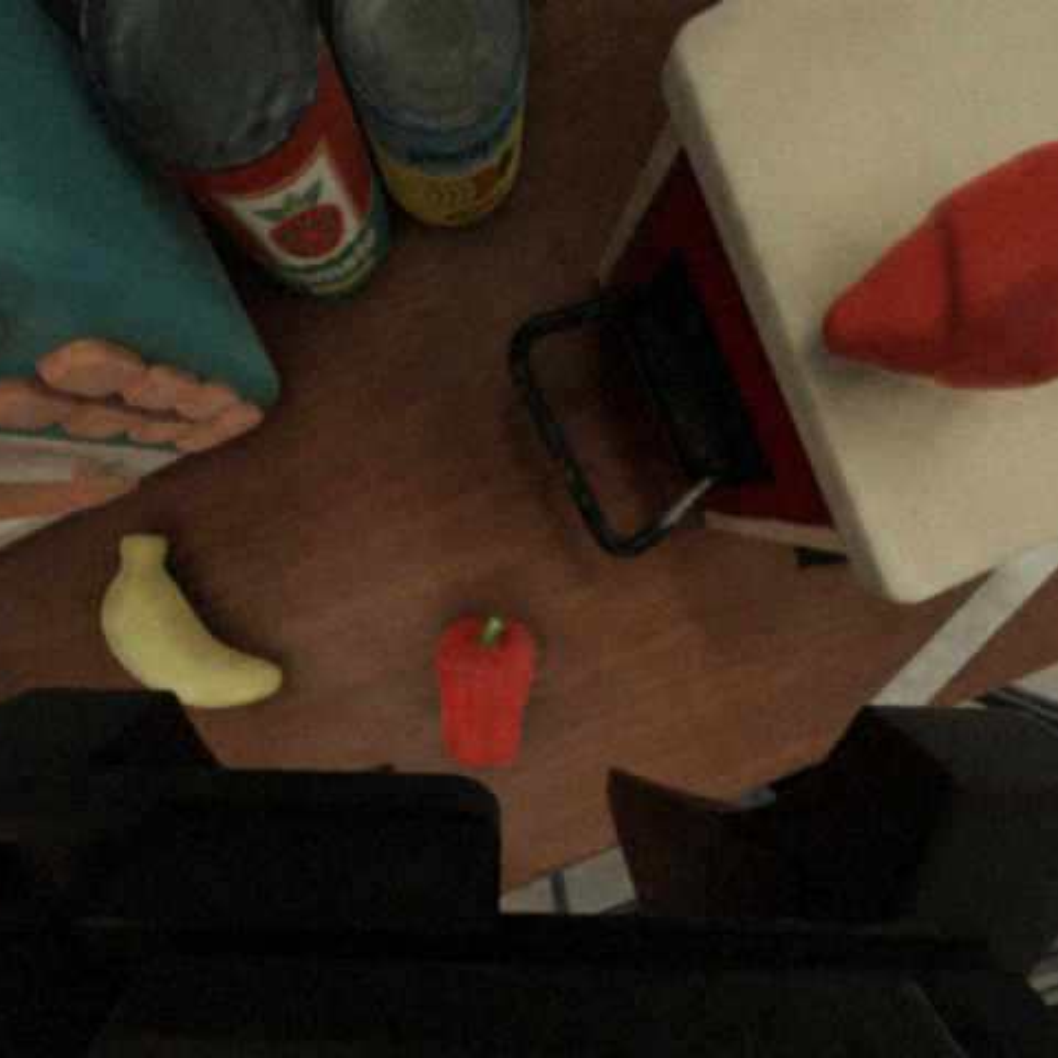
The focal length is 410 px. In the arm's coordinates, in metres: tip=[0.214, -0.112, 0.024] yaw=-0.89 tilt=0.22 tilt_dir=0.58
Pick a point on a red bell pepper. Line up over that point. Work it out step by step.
Red bell pepper: pixel (466, 675)
Going straight down, the gripper lands at: (499, 723)
Error right in the picture ≈ -0.014 m
Error up in the picture ≈ 0.024 m
Picture right, in the arm's axes = (cos(yaw), sin(yaw)) = (cos(-0.89), sin(-0.89)) = (0.629, -0.777)
Picture up, in the arm's axes = (-sin(yaw), cos(yaw)) = (0.777, 0.629)
Move = error right × picture right + error up × picture up = -0.014 × (0.629, -0.777) + 0.024 × (0.777, 0.629) = (0.010, 0.026) m
Target = tip + move = (0.214, -0.112) + (0.010, 0.026) = (0.224, -0.086) m
Distance to move = √(0.010² + 0.026²) = 0.028 m
Lined up before moving (within 0.02 m)? 0.028 ≥ 0.02, so no
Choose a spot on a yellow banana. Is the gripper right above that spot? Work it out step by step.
Yellow banana: pixel (157, 629)
Going straight down, the gripper lands at: (499, 723)
Error right in the picture ≈ -0.152 m
Error up in the picture ≈ 0.035 m
Picture right, in the arm's axes = (cos(yaw), sin(yaw)) = (cos(-0.89), sin(-0.89)) = (0.629, -0.777)
Picture up, in the arm's axes = (-sin(yaw), cos(yaw)) = (0.777, 0.629)
Move = error right × picture right + error up × picture up = -0.152 × (0.629, -0.777) + 0.035 × (0.777, 0.629) = (-0.068, 0.140) m
Target = tip + move = (0.214, -0.112) + (-0.068, 0.140) = (0.146, 0.028) m
Distance to move = √((-0.068)² + 0.140²) = 0.156 m
Lined up (within 0.02 m)? 0.156 ≥ 0.02, so no
